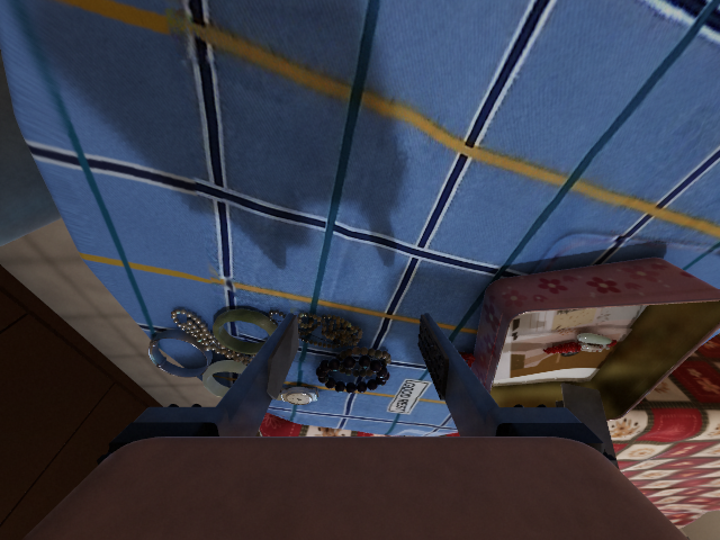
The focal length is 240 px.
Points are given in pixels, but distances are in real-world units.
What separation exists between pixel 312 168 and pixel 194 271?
14.3cm

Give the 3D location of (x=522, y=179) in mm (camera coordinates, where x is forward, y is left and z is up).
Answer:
(170, -113, 63)

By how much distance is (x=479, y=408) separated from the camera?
8.9cm

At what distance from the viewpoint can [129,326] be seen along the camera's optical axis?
45.77 inches

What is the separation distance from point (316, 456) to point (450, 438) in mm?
35

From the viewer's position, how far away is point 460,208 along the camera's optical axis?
18.3cm

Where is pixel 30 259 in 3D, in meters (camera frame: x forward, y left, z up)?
(0.922, 1.238, 0.040)

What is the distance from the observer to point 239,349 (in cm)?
26.6

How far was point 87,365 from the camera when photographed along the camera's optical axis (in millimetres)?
1198

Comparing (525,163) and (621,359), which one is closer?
(525,163)

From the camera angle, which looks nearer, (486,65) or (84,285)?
(486,65)

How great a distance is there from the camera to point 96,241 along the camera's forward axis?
0.640 ft

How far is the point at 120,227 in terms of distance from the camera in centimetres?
18.8

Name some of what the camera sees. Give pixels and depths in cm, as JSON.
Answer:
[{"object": "jade pendant", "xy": [572, 348], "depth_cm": 26.6}, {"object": "dark purple bead bracelet", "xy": [350, 386], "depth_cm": 31.9}, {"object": "green jade bangle", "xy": [218, 323], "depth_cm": 23.8}, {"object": "pink metal tin box", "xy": [686, 296], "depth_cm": 17.6}, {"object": "silver metal bangle", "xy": [180, 372], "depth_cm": 29.9}]

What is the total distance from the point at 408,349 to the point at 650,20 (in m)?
0.29

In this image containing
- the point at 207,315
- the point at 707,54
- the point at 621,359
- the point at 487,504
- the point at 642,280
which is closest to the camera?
the point at 487,504

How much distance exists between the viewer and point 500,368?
310 millimetres

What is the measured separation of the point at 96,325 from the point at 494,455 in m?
1.70
